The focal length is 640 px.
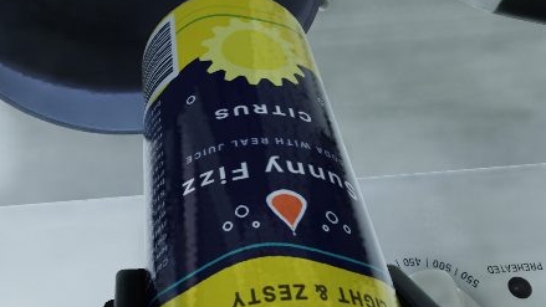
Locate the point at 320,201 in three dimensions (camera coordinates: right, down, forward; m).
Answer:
(0.009, 0.010, 0.142)

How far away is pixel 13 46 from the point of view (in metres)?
0.297

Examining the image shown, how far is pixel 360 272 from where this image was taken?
0.436 feet

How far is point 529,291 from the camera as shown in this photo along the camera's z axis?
0.310 meters

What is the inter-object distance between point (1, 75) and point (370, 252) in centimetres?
20.7

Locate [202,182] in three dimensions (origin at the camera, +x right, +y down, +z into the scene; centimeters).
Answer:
(-1.6, 0.6, 14.5)

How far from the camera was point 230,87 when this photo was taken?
164 millimetres

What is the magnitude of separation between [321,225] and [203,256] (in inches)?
1.00

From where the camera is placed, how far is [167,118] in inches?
6.58

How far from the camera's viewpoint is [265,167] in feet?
0.475

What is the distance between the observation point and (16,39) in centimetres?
30.2

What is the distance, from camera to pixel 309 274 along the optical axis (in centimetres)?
12.6

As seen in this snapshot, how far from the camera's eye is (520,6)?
14.15 inches

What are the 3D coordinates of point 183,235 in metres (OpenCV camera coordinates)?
(-0.020, 0.018, 0.138)
